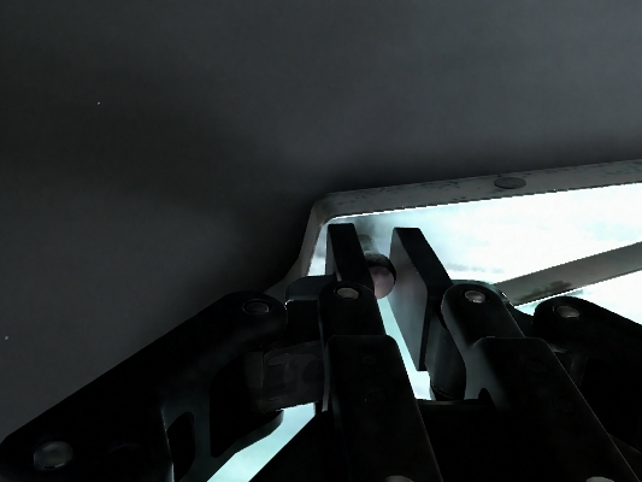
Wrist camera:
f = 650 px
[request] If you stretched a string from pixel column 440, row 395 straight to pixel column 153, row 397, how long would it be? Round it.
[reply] 7 centimetres
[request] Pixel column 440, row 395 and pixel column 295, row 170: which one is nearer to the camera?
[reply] pixel column 440, row 395
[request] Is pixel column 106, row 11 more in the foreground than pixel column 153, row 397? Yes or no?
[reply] no
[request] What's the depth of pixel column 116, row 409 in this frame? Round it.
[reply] 9 centimetres
